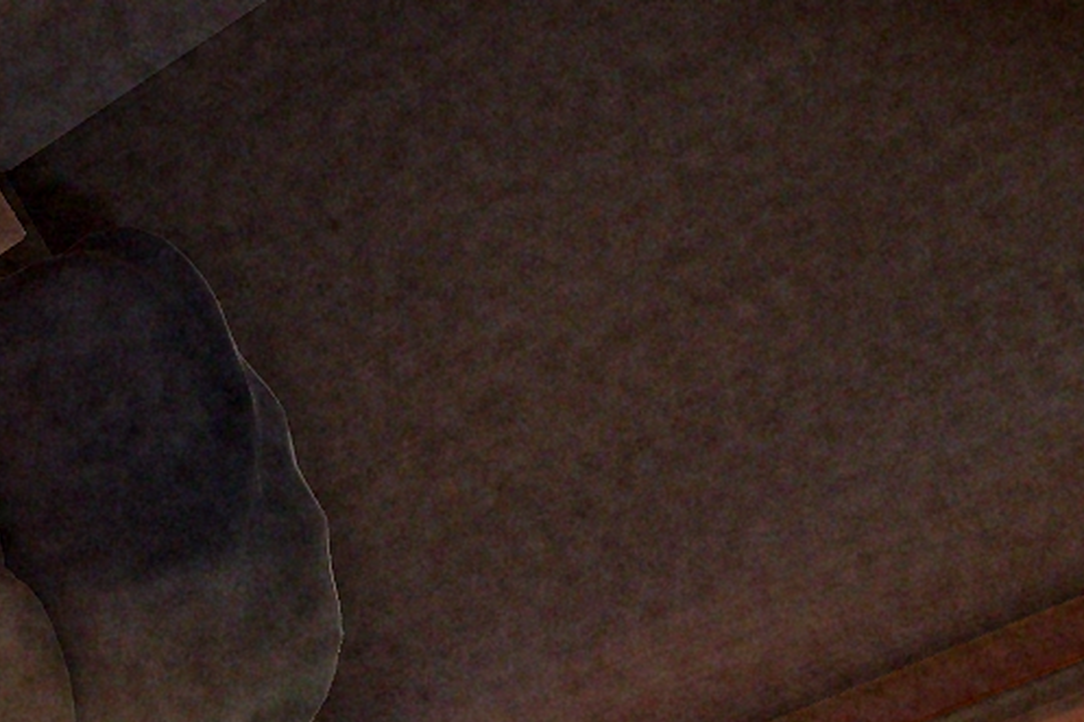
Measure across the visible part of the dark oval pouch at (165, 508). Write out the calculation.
True size ≈ 9.2 cm
Edge pixels: (11, 570), (294, 457)
Apparent size = sqrt((294 - 11)^2 + (570 - 457)^2) = 305 px
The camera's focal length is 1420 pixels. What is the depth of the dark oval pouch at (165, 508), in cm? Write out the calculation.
Depth = focal length * true size / apparent size = 1420 * 9.2 / 305 = 42.8 cm
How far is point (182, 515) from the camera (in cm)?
40.0
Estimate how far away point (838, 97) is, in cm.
42.0
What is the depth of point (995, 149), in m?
0.414
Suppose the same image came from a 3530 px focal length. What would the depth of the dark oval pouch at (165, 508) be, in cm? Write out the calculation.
Depth = focal length * true size / apparent size = 3530 * 9.2 / 305 = 106.5 cm
